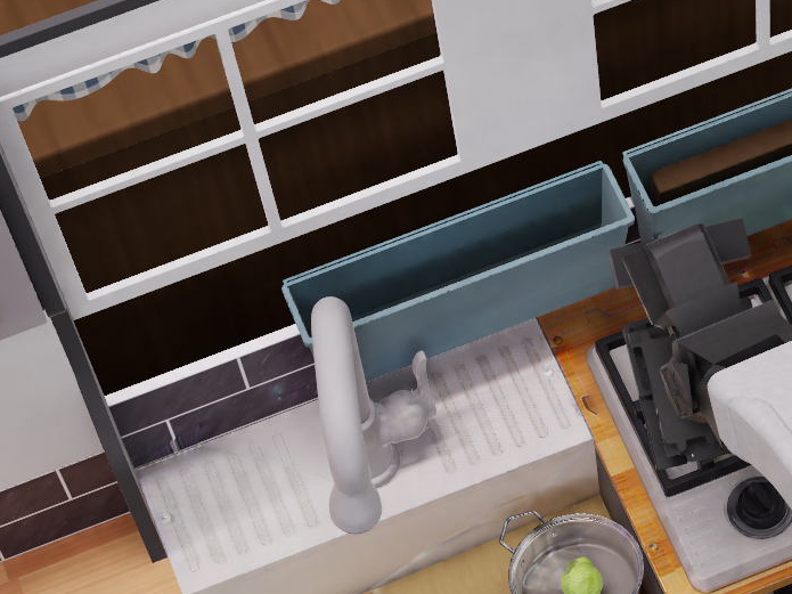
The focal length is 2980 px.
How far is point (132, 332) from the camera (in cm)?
232.0
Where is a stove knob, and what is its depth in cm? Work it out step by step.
Pixel: (758, 501)
Endpoints: (745, 488), (775, 525)
Span in pixels = √((775 - 745)² + (525 - 488)²) = 48 px
True span ≈ 3.4 cm
Depth = focal length · true span / span in pixels = 2980 · 3.4 / 48 = 211.1 cm
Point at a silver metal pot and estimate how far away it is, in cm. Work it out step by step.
Pixel: (550, 554)
Endpoints: (508, 575), (643, 575)
Span in pixels = 643 - 508 = 135 px
True span ≈ 9.8 cm
Depth = focal length · true span / span in pixels = 2980 · 9.8 / 135 = 216.3 cm
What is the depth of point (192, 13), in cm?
179.2
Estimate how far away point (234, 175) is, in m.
2.198
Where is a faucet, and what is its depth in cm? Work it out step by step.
Pixel: (339, 342)
Endpoints: (334, 297), (358, 533)
Span in pixels = √((358 - 334)² + (533 - 297)²) = 237 px
True span ≈ 15.9 cm
Depth = focal length · true span / span in pixels = 2980 · 15.9 / 237 = 199.9 cm
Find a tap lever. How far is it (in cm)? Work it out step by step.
Pixel: (398, 405)
Endpoints: (379, 402), (430, 392)
Span in pixels = √((430 - 379)² + (402 - 392)²) = 52 px
True span ≈ 3.8 cm
Depth = focal length · true span / span in pixels = 2980 · 3.8 / 52 = 217.8 cm
